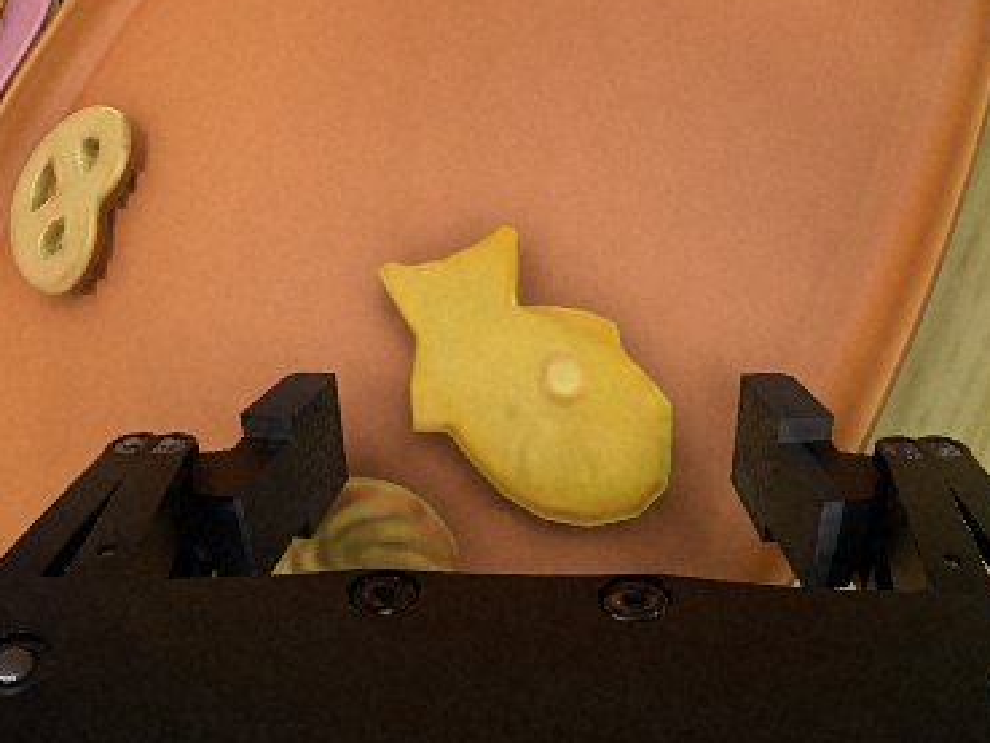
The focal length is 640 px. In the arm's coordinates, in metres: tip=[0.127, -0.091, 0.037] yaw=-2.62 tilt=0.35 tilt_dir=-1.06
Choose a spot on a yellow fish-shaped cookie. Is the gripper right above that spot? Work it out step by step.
Yellow fish-shaped cookie: pixel (602, 411)
Going straight down, the gripper lands at: (539, 432)
Error right in the picture ≈ 0.011 m
Error up in the picture ≈ 0.003 m
Picture right, in the arm's axes = (cos(yaw), sin(yaw)) = (cos(-2.62), sin(-2.62)) = (-0.867, -0.498)
Picture up, in the arm's axes = (-sin(yaw), cos(yaw)) = (0.498, -0.867)
Move = error right × picture right + error up × picture up = 0.011 × (-0.867, -0.498) + 0.003 × (0.498, -0.867) = (-0.008, -0.008) m
Goal = tip + move = (0.127, -0.091) + (-0.008, -0.008) = (0.119, -0.099) m
Length of the move = √((-0.008)² + (-0.008)²) = 0.011 m
Lined up (within 0.02 m)? 0.011 < 0.02, so yes
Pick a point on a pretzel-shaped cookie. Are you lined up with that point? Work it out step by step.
Pretzel-shaped cookie: pixel (89, 173)
Going straight down, the gripper lands at: (539, 432)
Error right in the picture ≈ -0.104 m
Error up in the picture ≈ 0.054 m
Picture right, in the arm's axes = (cos(yaw), sin(yaw)) = (cos(-2.62), sin(-2.62)) = (-0.867, -0.498)
Picture up, in the arm's axes = (-sin(yaw), cos(yaw)) = (0.498, -0.867)
Move = error right × picture right + error up × picture up = -0.104 × (-0.867, -0.498) + 0.054 × (0.498, -0.867) = (0.117, 0.005) m
Goal = tip + move = (0.127, -0.091) + (0.117, 0.005) = (0.244, -0.086) m
Length of the move = √(0.117² + 0.005²) = 0.117 m
Lined up (within 0.02 m)? 0.117 ≥ 0.02, so no
